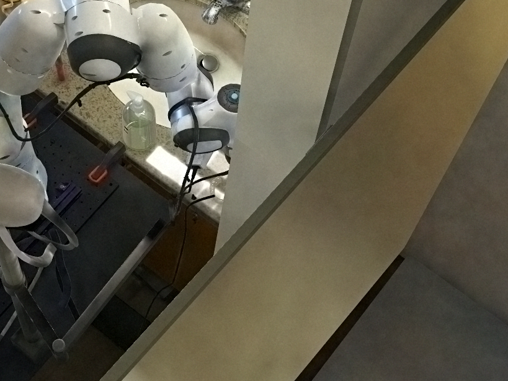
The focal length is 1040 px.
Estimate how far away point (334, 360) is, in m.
3.016
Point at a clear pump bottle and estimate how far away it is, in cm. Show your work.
Position in the image: (137, 108)
Edges: (122, 120), (155, 120)
Size in the image = 155 - 122 = 33 px
Physical size ≈ 7.3 cm
Depth = focal length · physical size / size in the image = 1040 · 7.3 / 33 = 230.1 cm
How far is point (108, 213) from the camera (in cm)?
230.9
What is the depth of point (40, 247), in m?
2.250
